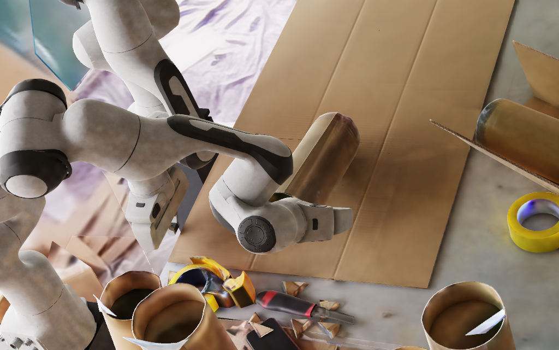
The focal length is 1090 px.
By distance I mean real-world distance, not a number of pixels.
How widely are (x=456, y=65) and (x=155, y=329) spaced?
110.6 centimetres

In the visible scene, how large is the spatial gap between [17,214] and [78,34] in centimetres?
56.6

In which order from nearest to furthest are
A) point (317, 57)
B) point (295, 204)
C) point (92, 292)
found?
1. point (295, 204)
2. point (317, 57)
3. point (92, 292)

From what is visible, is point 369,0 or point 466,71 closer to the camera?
point 466,71

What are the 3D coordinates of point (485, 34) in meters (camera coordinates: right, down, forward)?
(0.498, -0.339, 2.633)

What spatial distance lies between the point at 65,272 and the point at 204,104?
3.283ft

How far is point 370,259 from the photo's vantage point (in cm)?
223.3

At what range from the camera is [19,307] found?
217.6 cm

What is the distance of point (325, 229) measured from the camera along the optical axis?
203.6cm

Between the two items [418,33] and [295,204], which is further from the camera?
[418,33]

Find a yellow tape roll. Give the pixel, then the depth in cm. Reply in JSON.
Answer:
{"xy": [520, 208], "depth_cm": 217.2}

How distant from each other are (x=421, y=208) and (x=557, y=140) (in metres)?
0.317

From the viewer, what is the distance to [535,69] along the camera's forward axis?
2.319m

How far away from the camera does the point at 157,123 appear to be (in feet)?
6.131

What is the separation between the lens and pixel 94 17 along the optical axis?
210.0 cm

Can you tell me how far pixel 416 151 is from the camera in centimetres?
241.5

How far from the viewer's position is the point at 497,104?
7.479 feet

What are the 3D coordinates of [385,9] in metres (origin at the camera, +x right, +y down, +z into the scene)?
(0.274, -0.428, 2.809)
